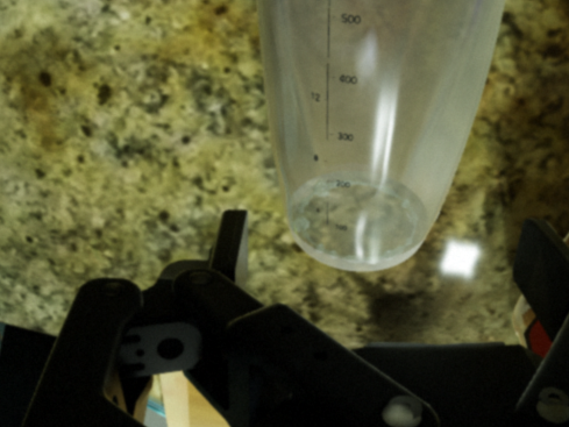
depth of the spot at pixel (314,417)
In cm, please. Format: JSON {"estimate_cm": 8.3}
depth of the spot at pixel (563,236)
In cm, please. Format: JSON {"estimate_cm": 29.8}
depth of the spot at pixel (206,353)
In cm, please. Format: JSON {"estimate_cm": 11.8}
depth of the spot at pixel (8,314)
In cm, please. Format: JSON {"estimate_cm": 40.3}
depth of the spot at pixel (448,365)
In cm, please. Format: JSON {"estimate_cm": 9.4}
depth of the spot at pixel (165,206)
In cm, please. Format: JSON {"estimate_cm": 31.5}
